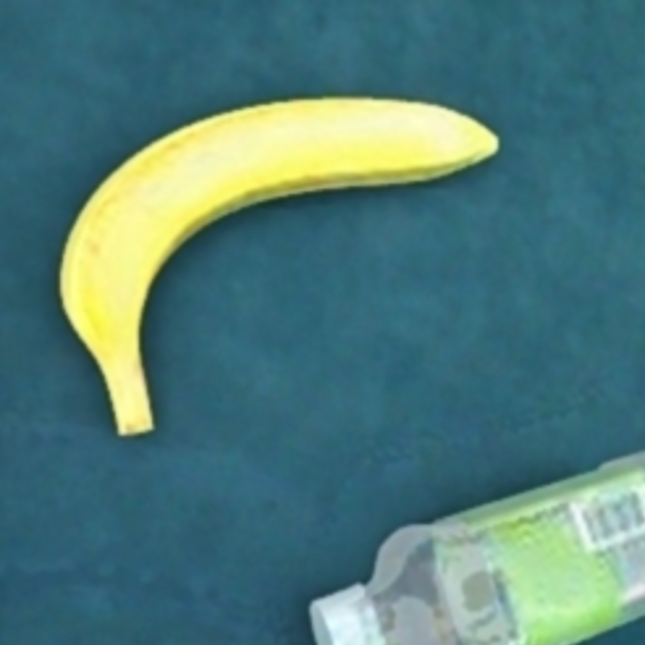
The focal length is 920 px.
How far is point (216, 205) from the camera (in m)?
0.346
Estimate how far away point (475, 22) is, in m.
0.425
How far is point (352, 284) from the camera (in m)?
0.383
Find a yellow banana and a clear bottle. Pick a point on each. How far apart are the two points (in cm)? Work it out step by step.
Yellow banana: pixel (308, 150), depth ≈ 35.3 cm
Clear bottle: pixel (512, 575), depth ≈ 32.4 cm
Gap across the image ≈ 17.2 cm
Depth gap = 35.3 − 32.4 = 2.9 cm
Straight-line distance = √(gap across the image² + depth gap²) = √(17.2² + 2.9²) = 17.4 cm
